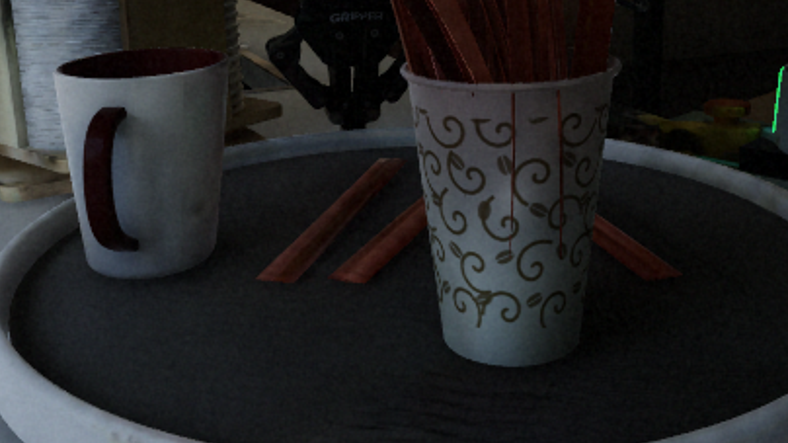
Measured across, the white mug comes to 78 mm.
The range from the camera to the white mug is 454 mm.
The photo places the white patterned paper cup at (510,299) at a depth of 384 mm.
